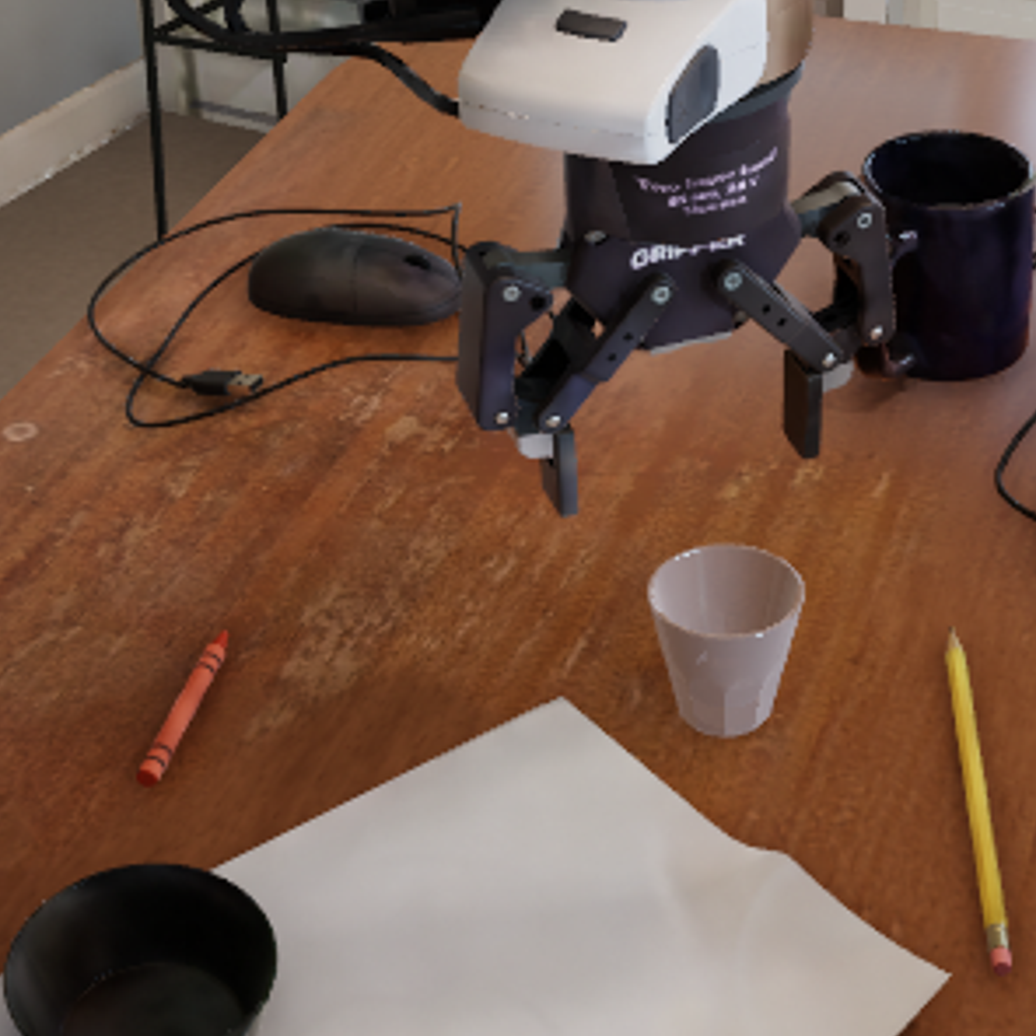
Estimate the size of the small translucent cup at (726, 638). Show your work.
Actual size ≈ 7.3 cm
Edges: (726, 546), (726, 738)
Apparent size = 738 − 546 = 192 px
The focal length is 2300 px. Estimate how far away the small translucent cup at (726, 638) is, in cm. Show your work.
Depth = focal length × actual size ÷ apparent size = 2300 × 7.3 ÷ 192 = 87.4 cm
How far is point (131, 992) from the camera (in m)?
0.754
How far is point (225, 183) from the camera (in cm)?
126.0
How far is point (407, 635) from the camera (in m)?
0.926
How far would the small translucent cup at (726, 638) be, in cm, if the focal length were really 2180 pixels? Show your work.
Depth = focal length × actual size ÷ apparent size = 2180 × 7.3 ÷ 192 = 82.9 cm
